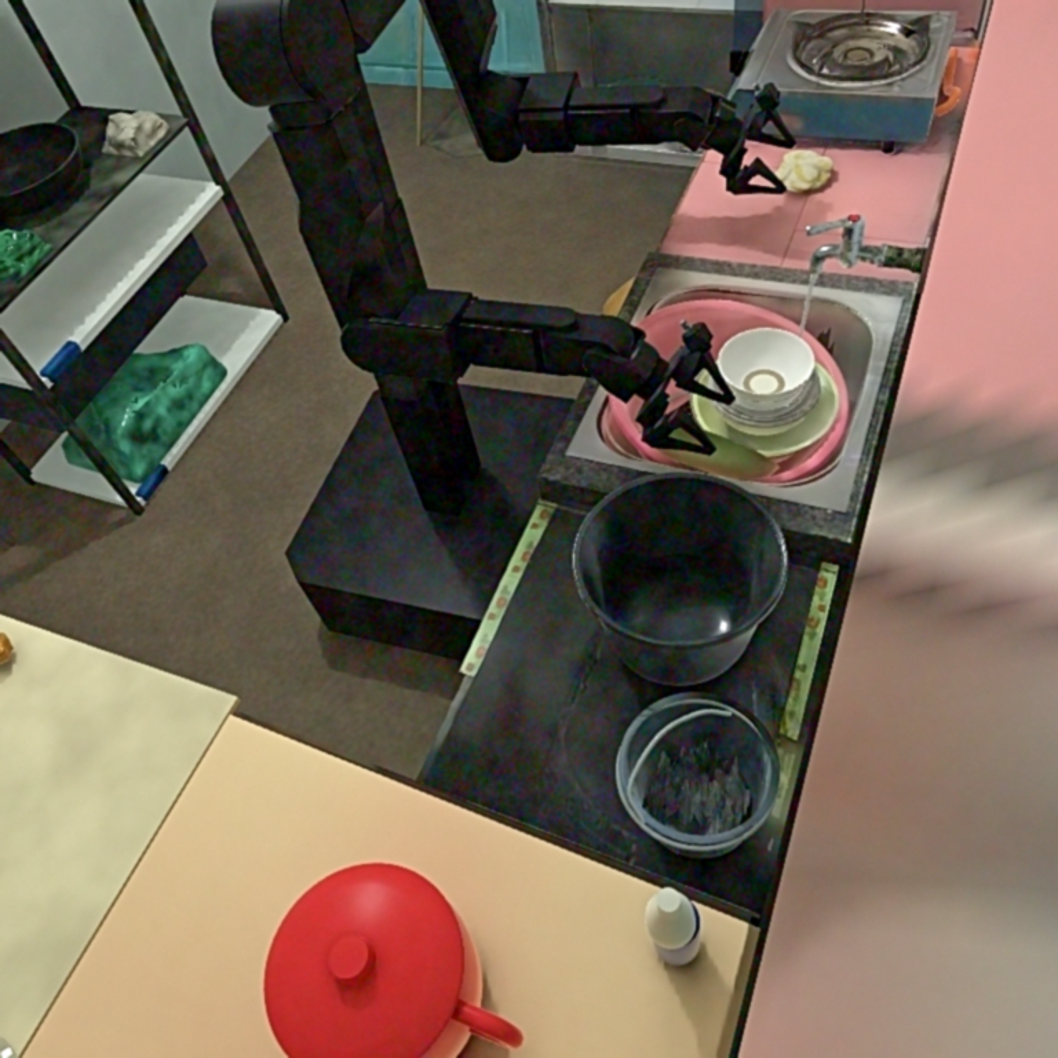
Between the black container near (683, 613) and the white bowl near (776, 360), the one more in the foreground is the black container.
The span of the black container near (683, 613) from edge to edge is 9 inches.
Of the two, the yellowish white dish cloth near (816, 168) and the silver tap near (845, 258), the one nearest the camera is the silver tap.
